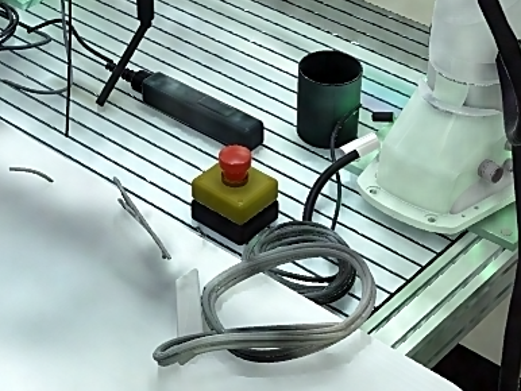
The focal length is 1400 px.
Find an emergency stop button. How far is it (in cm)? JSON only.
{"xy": [234, 189], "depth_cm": 159.8}
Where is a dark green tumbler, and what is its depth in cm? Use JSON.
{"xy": [327, 74], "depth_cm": 178.3}
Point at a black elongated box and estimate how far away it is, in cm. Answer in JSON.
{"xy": [224, 128], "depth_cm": 175.3}
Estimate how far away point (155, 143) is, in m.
1.781
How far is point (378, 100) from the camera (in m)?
1.842
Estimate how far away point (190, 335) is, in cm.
131.3
